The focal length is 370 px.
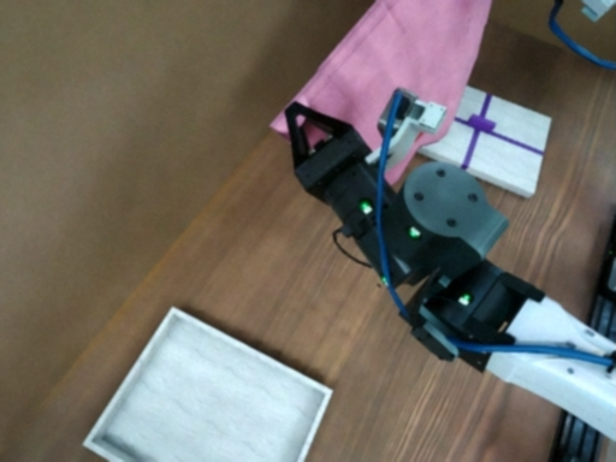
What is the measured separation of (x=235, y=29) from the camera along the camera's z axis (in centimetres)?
53.5

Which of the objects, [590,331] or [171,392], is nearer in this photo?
[590,331]

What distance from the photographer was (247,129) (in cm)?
73.4

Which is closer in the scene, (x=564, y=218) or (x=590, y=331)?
(x=590, y=331)

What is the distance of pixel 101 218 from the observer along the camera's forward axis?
48.5 cm

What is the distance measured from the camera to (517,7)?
0.995 m

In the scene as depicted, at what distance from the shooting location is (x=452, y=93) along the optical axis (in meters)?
0.579

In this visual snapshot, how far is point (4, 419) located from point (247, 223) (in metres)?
0.463

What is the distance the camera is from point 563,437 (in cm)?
59.8

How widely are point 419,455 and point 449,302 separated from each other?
0.422 meters

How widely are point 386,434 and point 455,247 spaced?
18.62 inches

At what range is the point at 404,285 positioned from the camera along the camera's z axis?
0.701 meters

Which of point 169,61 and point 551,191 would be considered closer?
point 169,61

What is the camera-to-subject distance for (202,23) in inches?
18.45

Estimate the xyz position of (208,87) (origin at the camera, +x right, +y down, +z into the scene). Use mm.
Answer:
(-147, -213, 549)

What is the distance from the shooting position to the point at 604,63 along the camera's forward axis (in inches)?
14.82

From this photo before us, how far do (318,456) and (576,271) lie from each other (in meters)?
0.609

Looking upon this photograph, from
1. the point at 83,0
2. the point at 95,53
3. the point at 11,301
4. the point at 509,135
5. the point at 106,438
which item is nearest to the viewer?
the point at 83,0

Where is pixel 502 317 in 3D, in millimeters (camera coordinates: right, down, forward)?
(154, 68, 295)

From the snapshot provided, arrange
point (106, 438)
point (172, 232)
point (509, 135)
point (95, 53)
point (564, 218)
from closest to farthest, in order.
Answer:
1. point (95, 53)
2. point (106, 438)
3. point (172, 232)
4. point (564, 218)
5. point (509, 135)

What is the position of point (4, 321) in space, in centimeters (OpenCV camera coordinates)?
(-34.9, 10.4, 42.6)

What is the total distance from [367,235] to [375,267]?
0.030 m

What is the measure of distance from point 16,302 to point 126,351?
22.6 centimetres
